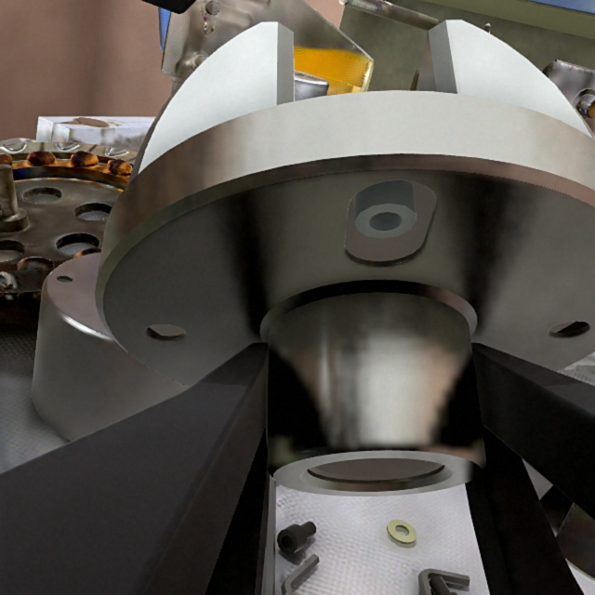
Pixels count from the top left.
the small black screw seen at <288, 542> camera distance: 20.1 centimetres.
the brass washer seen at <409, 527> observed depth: 22.4 centimetres.
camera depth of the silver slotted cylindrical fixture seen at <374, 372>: 8.2 centimetres.
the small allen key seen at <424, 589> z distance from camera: 19.9 centimetres.
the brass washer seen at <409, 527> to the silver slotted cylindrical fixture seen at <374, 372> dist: 16.1 centimetres.
